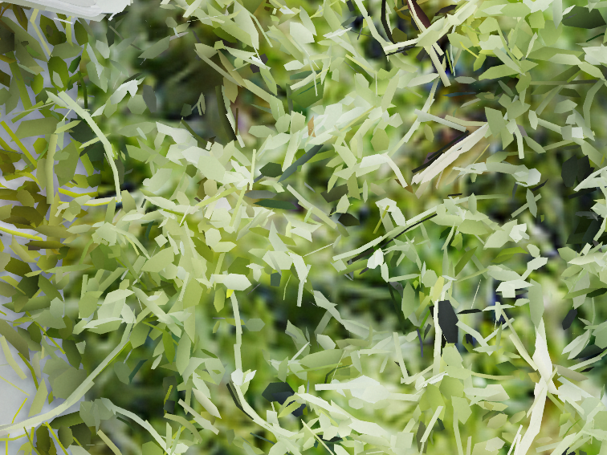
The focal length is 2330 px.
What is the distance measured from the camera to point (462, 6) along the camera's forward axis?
2.342ft

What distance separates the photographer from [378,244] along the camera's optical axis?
0.721 m

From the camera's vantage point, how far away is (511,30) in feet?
2.270

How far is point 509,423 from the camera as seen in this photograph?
0.695m

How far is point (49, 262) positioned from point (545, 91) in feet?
0.521

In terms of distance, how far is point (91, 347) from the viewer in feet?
2.287

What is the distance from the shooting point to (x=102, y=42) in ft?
2.395

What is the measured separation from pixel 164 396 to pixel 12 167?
0.274 ft

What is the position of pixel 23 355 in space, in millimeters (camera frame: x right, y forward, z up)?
(-82, 686, -38)

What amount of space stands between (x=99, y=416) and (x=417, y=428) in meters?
0.094

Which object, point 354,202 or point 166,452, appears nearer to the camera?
point 166,452

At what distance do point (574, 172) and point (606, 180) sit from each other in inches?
0.80

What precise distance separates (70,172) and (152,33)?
0.056m

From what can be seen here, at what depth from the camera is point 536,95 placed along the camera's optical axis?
72.5cm

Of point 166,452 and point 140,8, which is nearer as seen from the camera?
point 166,452

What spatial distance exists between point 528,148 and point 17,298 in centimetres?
16.4

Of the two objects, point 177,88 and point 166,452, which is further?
point 177,88

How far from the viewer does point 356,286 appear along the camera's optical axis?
72.3 cm

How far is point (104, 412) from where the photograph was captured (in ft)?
2.233

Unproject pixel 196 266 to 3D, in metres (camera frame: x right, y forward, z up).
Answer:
(-0.031, 0.683, -0.012)

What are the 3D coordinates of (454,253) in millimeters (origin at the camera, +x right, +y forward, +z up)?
(47, 718, -8)
